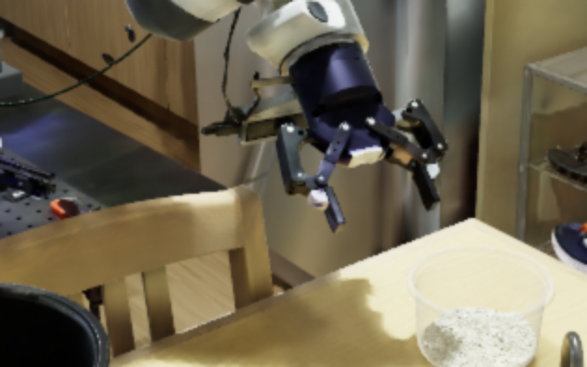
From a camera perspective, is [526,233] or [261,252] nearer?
[261,252]

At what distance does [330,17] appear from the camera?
43.79 inches

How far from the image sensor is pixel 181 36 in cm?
112.2

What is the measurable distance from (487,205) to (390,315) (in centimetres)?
122.9

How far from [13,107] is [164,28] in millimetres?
699

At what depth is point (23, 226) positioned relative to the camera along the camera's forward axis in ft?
4.556

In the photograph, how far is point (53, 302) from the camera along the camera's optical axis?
0.989m

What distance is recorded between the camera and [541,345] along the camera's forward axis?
1.189 meters

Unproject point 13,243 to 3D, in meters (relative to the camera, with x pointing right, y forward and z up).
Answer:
(-0.263, 1.167, -0.056)

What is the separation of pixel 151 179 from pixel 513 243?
452 mm

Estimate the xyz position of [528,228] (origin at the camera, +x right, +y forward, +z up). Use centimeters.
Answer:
(48.6, 254.2, -9.3)

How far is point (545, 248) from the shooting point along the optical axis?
2.602m

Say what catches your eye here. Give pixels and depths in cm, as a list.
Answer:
- plastic bowl (444, 341): 112.4 cm

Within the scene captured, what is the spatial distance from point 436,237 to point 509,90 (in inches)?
40.36

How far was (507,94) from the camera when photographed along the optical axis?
7.737ft

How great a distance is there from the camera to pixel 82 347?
0.974m
